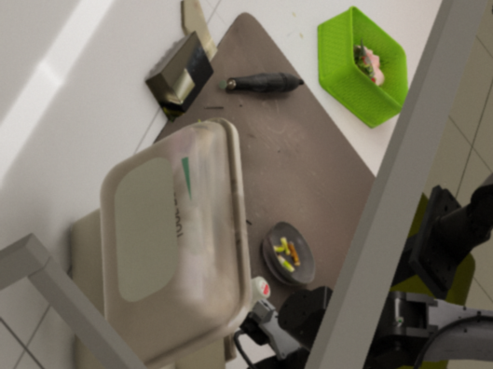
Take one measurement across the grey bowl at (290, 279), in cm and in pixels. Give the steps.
Real size ≈ 9.1 cm
Edges: (273, 225), (302, 284)
Size in the image = √((302 − 273)² + (284 − 225)²) = 66 px
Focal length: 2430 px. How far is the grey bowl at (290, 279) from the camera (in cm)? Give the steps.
Distance from the camera = focal length × real size ÷ size in the image = 2430 × 9.1 ÷ 66 = 335.0 cm
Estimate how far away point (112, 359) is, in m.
2.00
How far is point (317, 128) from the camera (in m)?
3.54
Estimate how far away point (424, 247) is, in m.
3.60
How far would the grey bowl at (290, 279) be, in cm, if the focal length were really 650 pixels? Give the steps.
Distance from the camera = focal length × real size ÷ size in the image = 650 × 9.1 ÷ 66 = 89.6 cm
